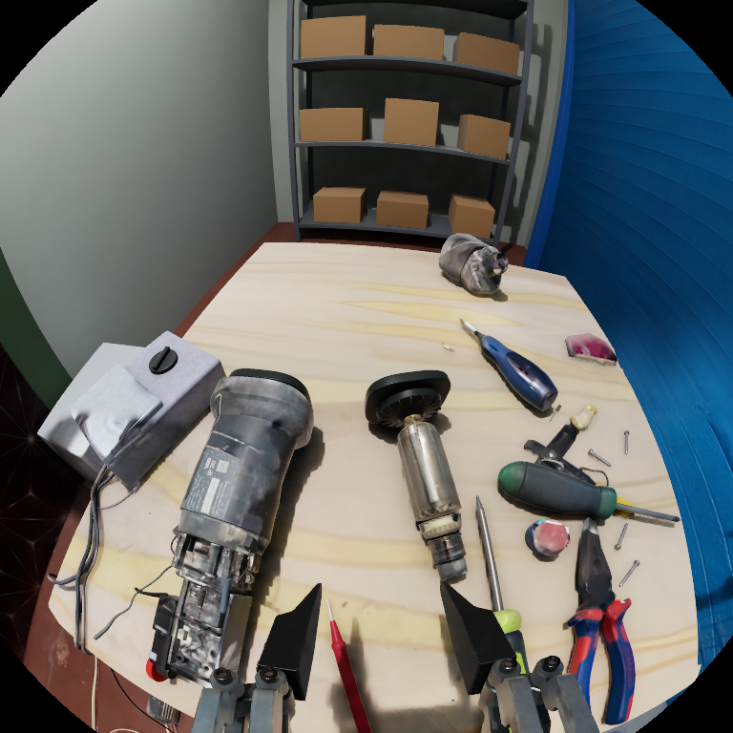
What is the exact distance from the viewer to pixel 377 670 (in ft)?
0.446

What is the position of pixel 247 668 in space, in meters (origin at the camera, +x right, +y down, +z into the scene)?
(-0.080, 0.202, 0.129)

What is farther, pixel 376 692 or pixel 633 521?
pixel 633 521

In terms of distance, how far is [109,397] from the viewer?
230 mm

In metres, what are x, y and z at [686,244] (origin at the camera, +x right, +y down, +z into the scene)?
(0.918, -0.349, 0.508)

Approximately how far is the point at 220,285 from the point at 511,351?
148.0 centimetres

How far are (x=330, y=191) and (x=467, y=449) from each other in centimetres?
186.2

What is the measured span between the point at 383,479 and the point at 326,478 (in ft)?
0.150

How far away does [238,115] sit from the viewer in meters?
1.207

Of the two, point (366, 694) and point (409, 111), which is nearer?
point (366, 694)

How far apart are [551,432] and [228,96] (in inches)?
73.50

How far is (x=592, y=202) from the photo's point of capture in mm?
995

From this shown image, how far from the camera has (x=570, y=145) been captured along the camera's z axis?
1067mm

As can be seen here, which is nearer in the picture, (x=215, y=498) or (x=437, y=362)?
(x=215, y=498)

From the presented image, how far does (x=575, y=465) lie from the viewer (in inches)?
9.73

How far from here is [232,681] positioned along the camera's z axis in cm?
4.8

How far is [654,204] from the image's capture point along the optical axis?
0.615 m
